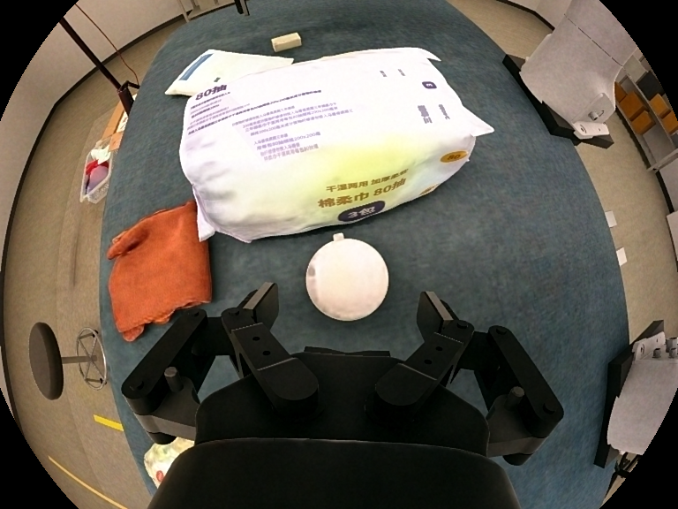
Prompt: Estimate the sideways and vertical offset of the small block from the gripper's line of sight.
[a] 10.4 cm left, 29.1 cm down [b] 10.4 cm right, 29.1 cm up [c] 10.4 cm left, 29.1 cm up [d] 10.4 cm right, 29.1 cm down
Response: c

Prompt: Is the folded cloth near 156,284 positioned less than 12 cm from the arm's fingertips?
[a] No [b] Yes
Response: a

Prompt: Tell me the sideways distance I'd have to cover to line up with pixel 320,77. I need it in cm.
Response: 1.9 cm left

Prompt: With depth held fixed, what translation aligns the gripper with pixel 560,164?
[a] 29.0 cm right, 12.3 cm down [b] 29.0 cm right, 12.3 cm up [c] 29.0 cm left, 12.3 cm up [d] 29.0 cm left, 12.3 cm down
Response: b

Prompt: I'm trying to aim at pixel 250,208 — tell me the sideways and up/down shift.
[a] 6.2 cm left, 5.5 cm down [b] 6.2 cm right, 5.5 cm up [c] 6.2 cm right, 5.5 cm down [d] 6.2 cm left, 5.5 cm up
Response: d

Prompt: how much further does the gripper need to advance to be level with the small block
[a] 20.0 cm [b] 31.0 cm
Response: a

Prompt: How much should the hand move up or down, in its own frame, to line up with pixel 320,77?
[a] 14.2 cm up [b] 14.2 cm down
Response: a

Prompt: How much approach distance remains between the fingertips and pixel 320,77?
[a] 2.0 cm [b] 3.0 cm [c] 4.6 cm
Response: a

